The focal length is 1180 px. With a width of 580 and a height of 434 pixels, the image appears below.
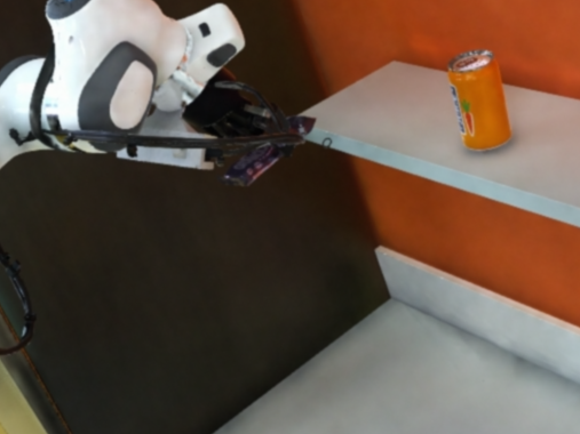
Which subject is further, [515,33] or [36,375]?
[36,375]

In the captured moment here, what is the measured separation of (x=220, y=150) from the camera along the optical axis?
4.029ft

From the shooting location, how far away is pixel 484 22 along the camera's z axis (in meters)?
1.457

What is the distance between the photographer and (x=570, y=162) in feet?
4.161

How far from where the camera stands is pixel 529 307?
174.0cm

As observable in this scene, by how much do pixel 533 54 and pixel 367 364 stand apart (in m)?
0.691

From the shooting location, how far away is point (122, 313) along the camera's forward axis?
69.01 inches

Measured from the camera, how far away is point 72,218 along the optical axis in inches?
65.58

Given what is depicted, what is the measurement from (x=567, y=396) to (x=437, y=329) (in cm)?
29.1

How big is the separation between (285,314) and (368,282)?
174mm

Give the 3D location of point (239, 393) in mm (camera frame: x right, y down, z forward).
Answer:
(-82, 286, 1918)

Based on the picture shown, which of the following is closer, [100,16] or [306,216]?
[100,16]

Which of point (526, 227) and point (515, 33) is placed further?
point (526, 227)

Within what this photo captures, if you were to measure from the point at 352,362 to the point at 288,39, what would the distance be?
1.776 feet

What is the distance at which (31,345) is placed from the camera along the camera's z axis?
1680 mm

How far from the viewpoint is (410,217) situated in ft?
6.177

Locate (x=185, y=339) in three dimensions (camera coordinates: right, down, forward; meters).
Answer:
(-0.161, 0.190, 1.830)
